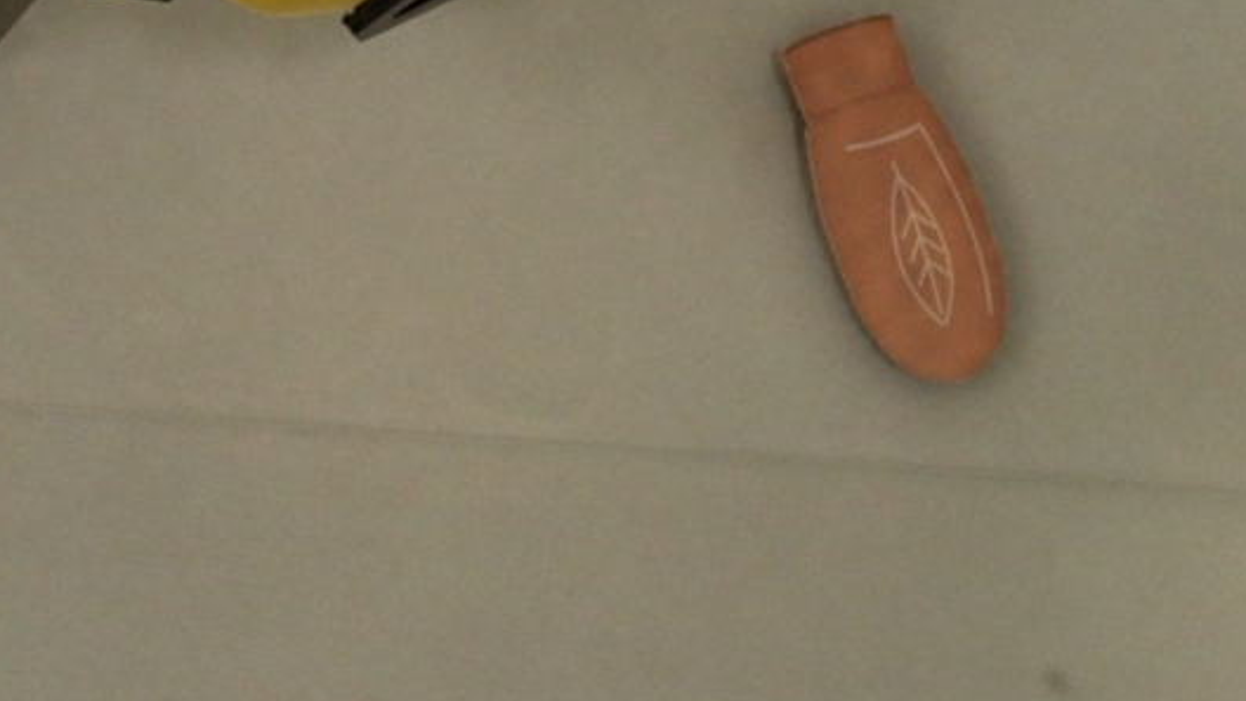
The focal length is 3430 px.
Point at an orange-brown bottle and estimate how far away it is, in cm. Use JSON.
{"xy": [900, 194], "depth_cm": 94.9}
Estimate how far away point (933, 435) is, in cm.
95.8
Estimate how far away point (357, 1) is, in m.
0.823
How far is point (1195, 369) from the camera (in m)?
0.967
